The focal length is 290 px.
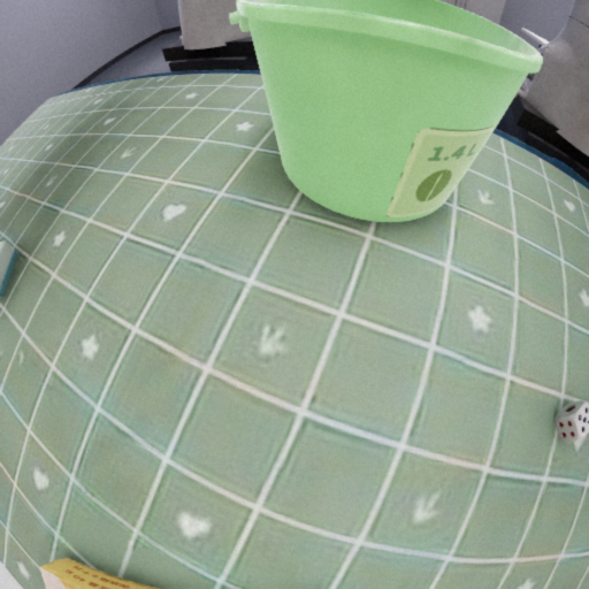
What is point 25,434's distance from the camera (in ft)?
0.359

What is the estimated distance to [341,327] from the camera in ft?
0.438

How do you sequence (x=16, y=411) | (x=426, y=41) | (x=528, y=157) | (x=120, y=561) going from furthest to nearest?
(x=528, y=157)
(x=16, y=411)
(x=120, y=561)
(x=426, y=41)

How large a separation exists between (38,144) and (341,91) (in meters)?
0.442

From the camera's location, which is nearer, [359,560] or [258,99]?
[359,560]

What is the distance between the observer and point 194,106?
228 mm

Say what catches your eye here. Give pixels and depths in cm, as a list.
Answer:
- green bucket (361, 96): 8.3 cm
- white die (574, 428): 8.7 cm

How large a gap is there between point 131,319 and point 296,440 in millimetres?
106

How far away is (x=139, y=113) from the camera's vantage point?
0.776ft

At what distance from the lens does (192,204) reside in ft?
0.558

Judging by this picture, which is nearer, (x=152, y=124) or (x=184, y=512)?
(x=184, y=512)

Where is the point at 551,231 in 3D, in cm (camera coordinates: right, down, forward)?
(19.6, -4.8, 15.4)

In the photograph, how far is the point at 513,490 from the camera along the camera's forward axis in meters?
0.092

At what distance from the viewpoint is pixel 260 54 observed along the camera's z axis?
0.094 meters

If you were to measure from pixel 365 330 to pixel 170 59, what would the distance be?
1.571 feet

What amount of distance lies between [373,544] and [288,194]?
0.193 meters

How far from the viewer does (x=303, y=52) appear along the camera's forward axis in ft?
0.248

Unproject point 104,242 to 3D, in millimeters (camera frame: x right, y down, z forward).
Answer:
(-129, -35, 163)
